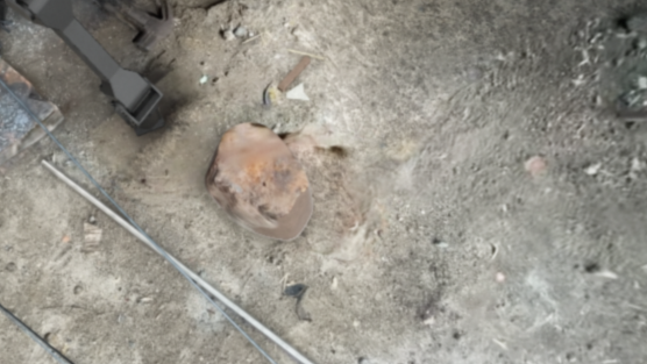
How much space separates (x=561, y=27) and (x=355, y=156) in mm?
590

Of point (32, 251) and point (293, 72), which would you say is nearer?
point (32, 251)

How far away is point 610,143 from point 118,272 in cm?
110.6

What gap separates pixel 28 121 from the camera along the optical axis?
5.155ft

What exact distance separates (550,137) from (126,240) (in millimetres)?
949

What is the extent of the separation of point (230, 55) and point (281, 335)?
2.086 feet

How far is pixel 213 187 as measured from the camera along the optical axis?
4.924 ft

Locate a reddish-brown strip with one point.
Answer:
[303,65]

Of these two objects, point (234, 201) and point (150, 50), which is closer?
point (234, 201)

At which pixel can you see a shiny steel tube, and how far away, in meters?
[257, 326], 1.533 meters

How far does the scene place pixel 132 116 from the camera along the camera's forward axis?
5.057ft

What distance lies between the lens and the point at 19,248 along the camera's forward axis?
61.37 inches

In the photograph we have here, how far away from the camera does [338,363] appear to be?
1544mm

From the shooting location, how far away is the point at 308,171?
165.6 centimetres

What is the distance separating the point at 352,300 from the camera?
1581 mm

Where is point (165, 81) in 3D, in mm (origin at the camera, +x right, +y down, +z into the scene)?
(-350, -222, 1704)

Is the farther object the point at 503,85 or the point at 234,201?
the point at 503,85

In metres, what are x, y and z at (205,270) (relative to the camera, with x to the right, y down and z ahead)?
(-0.243, 0.182, 1.578)

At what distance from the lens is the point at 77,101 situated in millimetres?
1661
